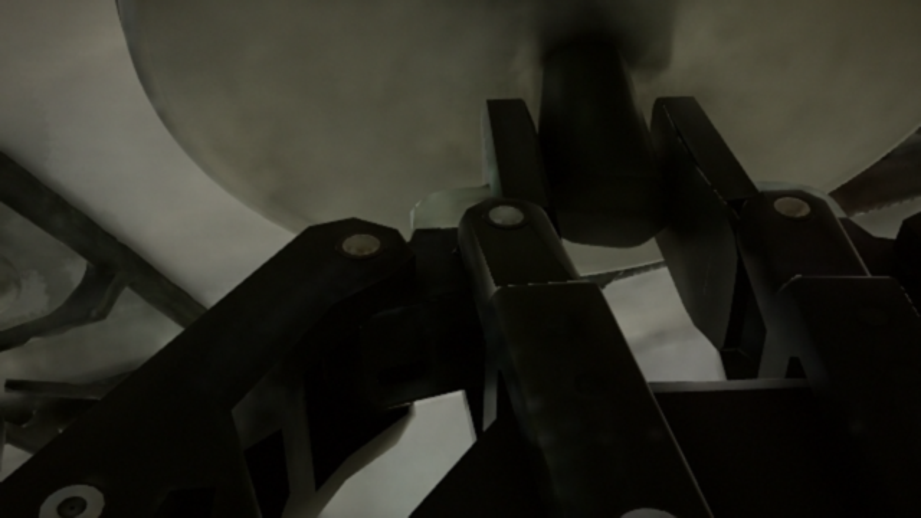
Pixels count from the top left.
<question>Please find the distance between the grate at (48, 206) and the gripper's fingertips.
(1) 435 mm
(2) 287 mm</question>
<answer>(2)</answer>
